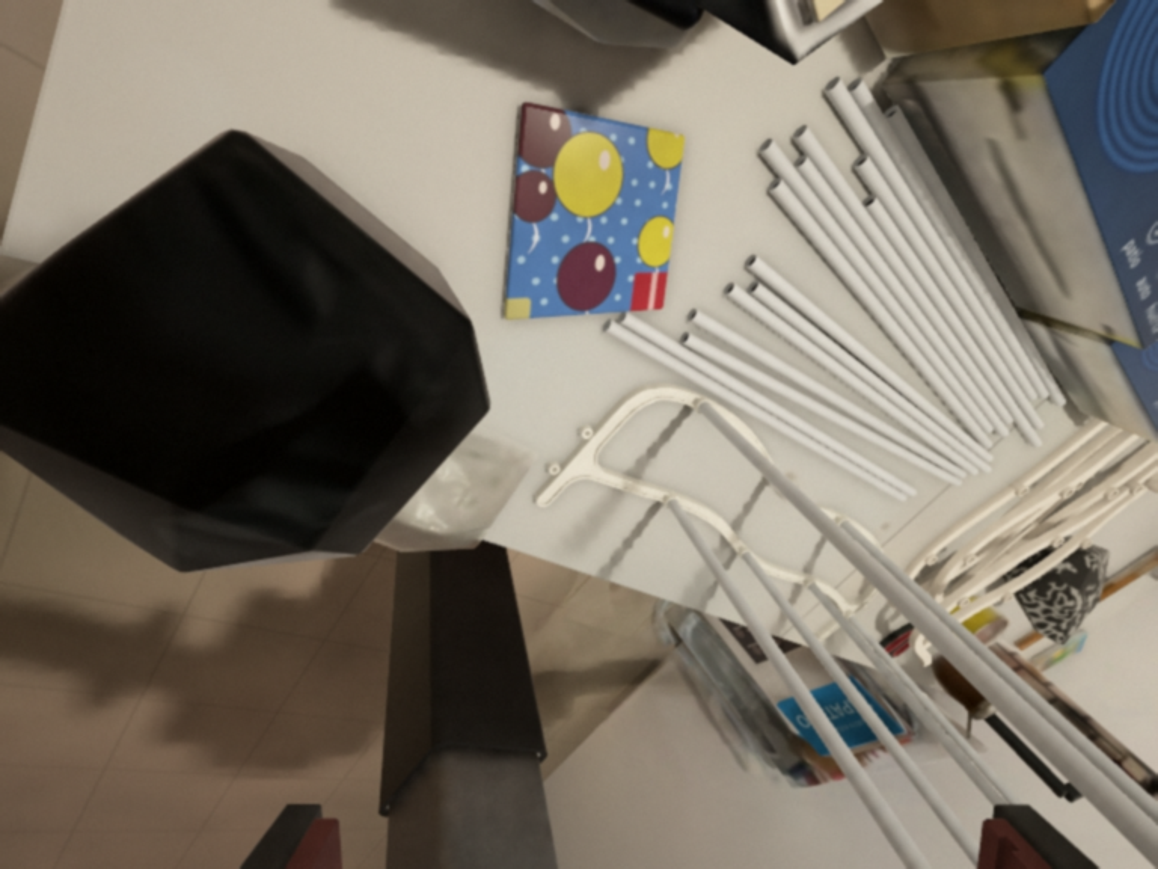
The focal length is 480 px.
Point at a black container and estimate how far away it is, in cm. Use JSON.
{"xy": [267, 397], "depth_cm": 18.4}
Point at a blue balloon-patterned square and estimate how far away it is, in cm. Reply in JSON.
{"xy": [612, 225], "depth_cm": 34.8}
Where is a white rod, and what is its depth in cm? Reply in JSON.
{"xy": [1122, 813], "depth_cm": 17.5}
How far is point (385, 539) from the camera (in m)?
0.454
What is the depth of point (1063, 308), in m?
0.446
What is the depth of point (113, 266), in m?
0.165
